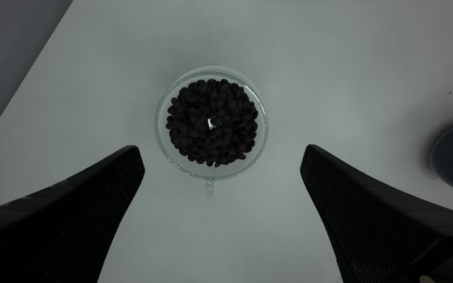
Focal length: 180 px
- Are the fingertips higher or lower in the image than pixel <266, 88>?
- Lower
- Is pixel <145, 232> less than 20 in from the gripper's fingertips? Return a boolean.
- True
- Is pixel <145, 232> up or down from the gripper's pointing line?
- Down
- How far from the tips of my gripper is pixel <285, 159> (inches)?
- 6 in
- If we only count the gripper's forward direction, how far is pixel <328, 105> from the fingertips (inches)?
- 4 in
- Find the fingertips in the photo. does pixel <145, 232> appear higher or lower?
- Lower
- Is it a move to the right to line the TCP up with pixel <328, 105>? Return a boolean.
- True
